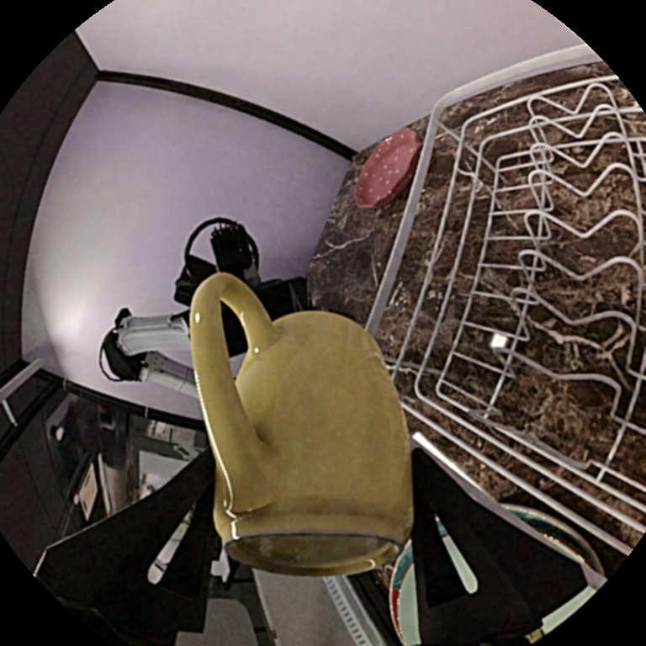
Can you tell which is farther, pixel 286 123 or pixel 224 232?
pixel 286 123

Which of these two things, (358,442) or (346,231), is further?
(346,231)

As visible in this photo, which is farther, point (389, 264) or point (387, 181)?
point (387, 181)

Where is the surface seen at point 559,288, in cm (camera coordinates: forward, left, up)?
(16.2, -20.3, 2.9)

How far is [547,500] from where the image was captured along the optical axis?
7.6 cm

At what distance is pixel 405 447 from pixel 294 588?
54.7 centimetres

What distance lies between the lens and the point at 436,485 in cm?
6.5

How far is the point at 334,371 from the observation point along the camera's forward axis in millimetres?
87

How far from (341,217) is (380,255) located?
0.259m

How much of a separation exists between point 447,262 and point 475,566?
0.313m

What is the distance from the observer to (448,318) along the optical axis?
0.274 meters

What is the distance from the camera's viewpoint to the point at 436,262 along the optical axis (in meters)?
0.313

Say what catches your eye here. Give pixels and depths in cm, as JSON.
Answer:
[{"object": "pink plate", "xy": [372, 184], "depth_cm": 51.1}, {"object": "yellow mug", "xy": [320, 438], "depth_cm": 6.5}, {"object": "white wire dish rack", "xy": [393, 269], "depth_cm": 20.4}]

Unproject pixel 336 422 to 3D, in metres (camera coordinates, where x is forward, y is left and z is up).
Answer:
(0.070, -0.004, -0.027)

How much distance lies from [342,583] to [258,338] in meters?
0.398

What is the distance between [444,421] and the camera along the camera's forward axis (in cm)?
23.9

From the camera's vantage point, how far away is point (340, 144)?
69.7 centimetres

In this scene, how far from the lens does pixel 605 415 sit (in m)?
0.103
